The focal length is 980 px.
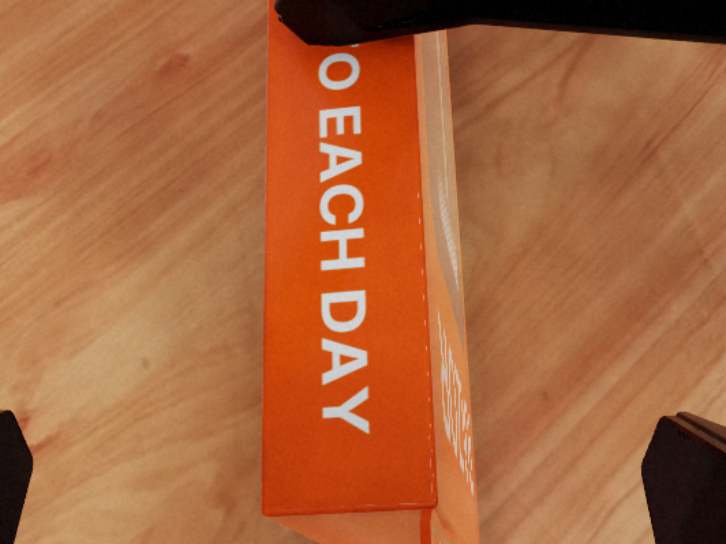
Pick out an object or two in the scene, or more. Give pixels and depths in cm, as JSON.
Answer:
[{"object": "orange razor box", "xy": [371, 192], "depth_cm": 14.2}]

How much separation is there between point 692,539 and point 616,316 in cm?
14.1

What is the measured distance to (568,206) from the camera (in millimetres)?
252

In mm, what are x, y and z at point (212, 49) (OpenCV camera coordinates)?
(-42, -62, 273)

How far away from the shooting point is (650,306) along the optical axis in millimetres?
241

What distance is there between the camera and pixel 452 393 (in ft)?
0.547

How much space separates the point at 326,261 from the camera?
0.459ft

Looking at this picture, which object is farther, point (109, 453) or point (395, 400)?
point (109, 453)

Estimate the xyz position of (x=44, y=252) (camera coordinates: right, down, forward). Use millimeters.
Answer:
(-82, -5, 252)

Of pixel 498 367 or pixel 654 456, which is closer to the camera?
pixel 654 456

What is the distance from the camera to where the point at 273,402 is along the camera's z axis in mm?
134

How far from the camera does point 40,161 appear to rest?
26.1cm

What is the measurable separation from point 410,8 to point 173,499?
136 millimetres

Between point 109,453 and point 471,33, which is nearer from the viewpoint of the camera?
point 109,453

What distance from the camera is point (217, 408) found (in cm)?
23.5

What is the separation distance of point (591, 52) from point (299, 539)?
0.496 feet

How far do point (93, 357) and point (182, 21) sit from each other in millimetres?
100

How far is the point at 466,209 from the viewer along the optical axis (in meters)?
0.252
